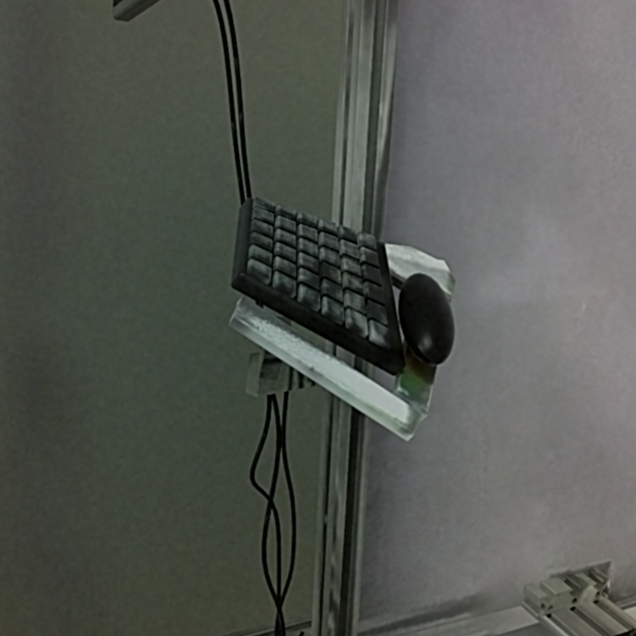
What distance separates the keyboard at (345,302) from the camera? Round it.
40cm
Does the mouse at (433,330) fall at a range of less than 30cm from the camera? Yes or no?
no
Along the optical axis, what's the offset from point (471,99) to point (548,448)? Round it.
12cm
